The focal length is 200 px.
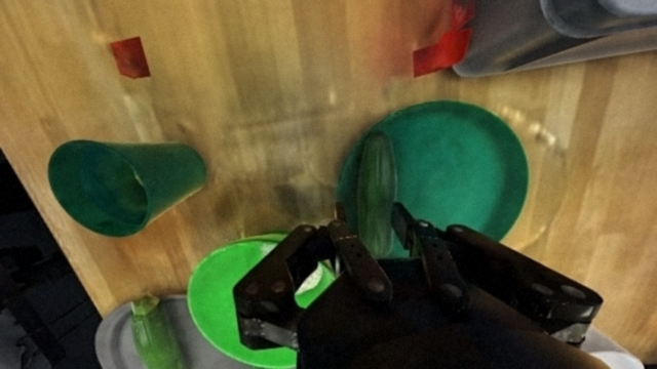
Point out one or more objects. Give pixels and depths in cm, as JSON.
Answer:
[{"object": "zucchini", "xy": [144, 315], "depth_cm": 24.5}, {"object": "dark green cup", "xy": [90, 190], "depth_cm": 16.8}]

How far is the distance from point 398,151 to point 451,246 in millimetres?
113

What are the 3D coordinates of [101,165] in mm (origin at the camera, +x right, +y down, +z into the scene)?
(-197, -16, 172)

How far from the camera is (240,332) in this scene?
7.9 centimetres

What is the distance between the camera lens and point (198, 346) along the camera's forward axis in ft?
1.017

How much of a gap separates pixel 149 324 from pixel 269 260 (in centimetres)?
28.9

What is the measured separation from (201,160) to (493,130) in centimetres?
29.3

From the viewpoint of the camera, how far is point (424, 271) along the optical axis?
87 millimetres

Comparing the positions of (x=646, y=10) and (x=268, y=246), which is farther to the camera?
(x=268, y=246)

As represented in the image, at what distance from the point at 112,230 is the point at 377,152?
9.01 inches

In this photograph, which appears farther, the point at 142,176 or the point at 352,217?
the point at 352,217

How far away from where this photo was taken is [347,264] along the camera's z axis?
0.285 ft

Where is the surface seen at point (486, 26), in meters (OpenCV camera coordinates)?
(0.108, -0.109, 0.136)

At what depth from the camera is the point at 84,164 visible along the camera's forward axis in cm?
16.1

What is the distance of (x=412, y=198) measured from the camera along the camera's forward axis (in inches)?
8.59

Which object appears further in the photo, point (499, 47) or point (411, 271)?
point (499, 47)

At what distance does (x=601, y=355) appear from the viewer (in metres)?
0.198

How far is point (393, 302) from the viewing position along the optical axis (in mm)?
70
